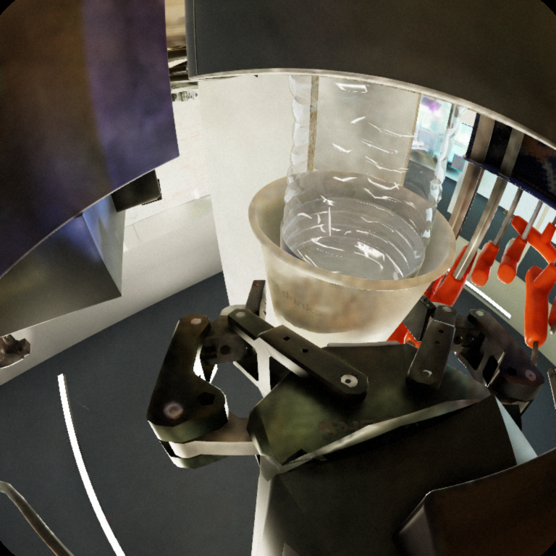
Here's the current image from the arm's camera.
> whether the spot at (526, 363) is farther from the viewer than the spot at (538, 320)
No.
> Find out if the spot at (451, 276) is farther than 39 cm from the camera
No.
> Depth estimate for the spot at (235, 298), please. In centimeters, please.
About 74.5 cm.
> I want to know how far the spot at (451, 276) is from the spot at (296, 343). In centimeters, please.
About 16.7 cm.
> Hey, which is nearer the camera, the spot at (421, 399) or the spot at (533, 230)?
The spot at (421, 399).
